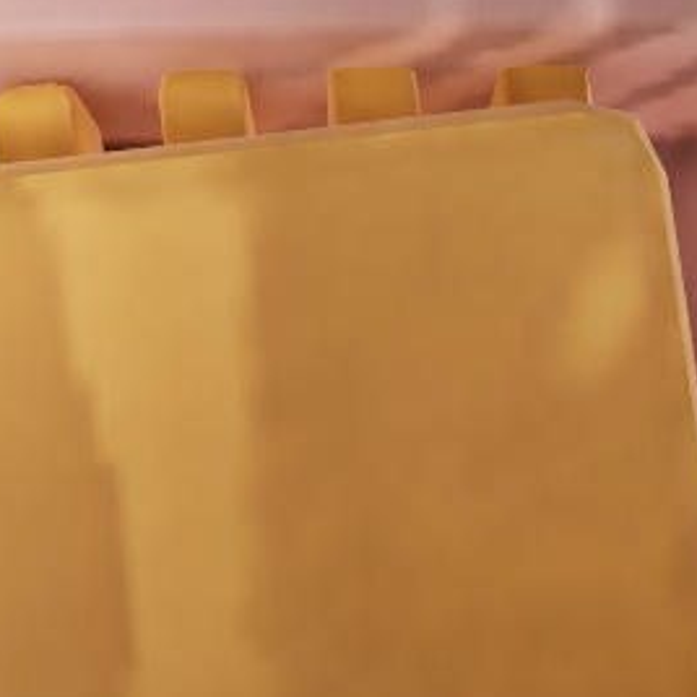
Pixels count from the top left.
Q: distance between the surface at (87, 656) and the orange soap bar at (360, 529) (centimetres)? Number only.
2.1
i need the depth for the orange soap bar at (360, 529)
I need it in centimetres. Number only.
10.4
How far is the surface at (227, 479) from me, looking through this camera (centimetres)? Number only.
10.3
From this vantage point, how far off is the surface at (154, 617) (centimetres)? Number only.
10.3
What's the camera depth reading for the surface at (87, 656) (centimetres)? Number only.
10.2
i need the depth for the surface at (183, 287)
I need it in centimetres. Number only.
10.3
